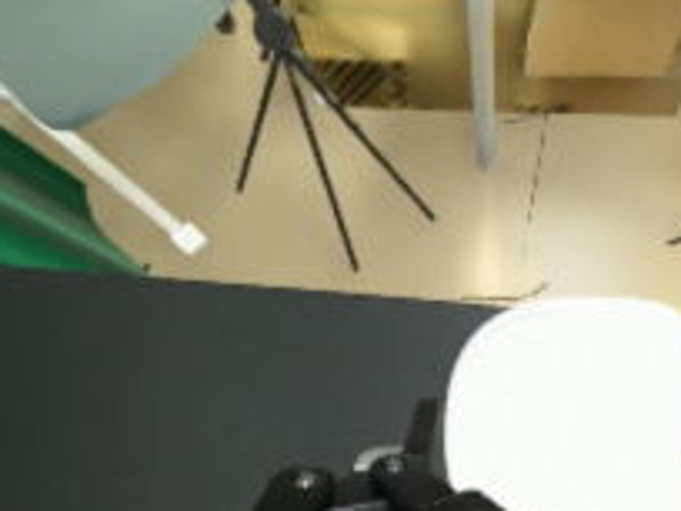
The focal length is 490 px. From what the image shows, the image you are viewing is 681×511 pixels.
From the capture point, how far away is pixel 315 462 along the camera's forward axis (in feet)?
1.141

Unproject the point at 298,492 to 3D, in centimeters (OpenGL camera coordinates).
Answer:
(-0.7, -5.0, -9.8)

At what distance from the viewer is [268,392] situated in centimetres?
37.9

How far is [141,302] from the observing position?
1.433 ft

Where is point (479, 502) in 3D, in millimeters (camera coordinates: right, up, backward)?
(25, -45, -79)

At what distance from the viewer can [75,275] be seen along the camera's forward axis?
1.517 ft

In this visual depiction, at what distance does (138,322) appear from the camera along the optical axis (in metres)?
0.431

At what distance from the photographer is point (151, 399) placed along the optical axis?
40.2 cm

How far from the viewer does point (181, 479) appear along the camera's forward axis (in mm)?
371

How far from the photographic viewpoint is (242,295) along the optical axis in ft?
1.365

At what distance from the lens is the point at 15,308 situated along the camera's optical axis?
1.523ft

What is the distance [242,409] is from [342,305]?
0.348 feet

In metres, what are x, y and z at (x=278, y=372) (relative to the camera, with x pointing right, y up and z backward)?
(-0.039, -0.094, -0.383)
